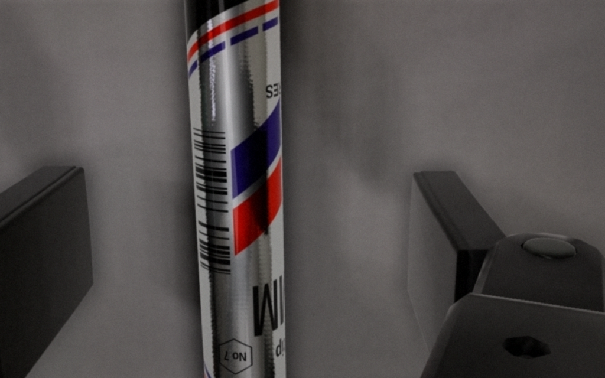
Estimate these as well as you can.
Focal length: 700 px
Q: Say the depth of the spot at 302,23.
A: ~122 mm
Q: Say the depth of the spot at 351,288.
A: ~136 mm
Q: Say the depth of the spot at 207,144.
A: ~113 mm
